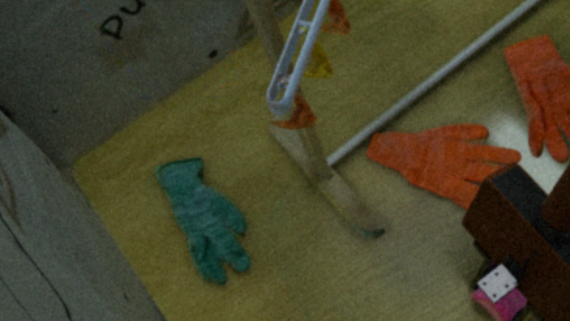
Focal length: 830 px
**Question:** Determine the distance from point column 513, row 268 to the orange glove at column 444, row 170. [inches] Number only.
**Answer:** 8.2

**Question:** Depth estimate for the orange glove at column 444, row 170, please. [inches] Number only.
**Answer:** 40.0

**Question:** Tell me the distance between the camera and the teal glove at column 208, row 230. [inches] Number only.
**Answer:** 41.0

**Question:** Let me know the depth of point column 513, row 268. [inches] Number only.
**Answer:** 32.9

